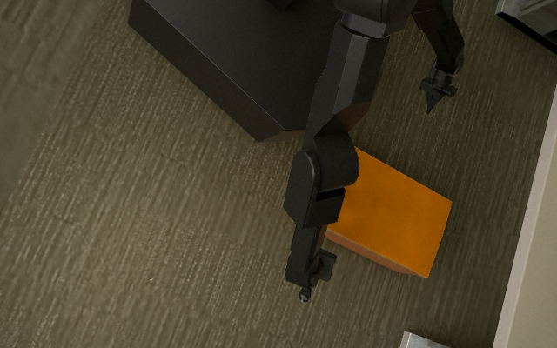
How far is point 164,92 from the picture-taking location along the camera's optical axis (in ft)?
4.544

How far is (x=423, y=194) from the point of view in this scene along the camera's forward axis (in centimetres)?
148.1

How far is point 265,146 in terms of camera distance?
4.866 feet

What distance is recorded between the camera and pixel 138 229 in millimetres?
1329

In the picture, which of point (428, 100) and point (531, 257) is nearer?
point (531, 257)

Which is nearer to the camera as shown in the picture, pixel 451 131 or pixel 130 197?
pixel 130 197

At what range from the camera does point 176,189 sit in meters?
1.375

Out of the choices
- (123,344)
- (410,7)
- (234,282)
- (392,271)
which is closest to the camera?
(410,7)

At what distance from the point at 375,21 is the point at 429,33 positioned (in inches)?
25.40

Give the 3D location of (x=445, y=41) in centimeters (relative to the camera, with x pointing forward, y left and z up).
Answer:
(135.7, -46.1, 36.7)

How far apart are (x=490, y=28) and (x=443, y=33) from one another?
2.124 feet

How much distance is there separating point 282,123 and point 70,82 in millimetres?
573

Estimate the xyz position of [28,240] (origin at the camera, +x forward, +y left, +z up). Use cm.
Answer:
(123.0, 62.7, -16.7)

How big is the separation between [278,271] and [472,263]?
0.731m

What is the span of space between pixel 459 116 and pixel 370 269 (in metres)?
0.651

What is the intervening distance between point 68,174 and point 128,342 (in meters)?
0.469

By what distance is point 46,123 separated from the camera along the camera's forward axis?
4.159ft

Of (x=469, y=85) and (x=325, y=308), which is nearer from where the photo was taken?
(x=325, y=308)

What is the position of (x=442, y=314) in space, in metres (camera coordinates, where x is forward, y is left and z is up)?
(1.666, -0.557, -0.477)

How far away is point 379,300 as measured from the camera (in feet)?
5.186

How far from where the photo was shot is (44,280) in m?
1.236

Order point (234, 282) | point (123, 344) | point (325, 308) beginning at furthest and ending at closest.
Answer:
point (325, 308)
point (234, 282)
point (123, 344)

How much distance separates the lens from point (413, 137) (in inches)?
66.28
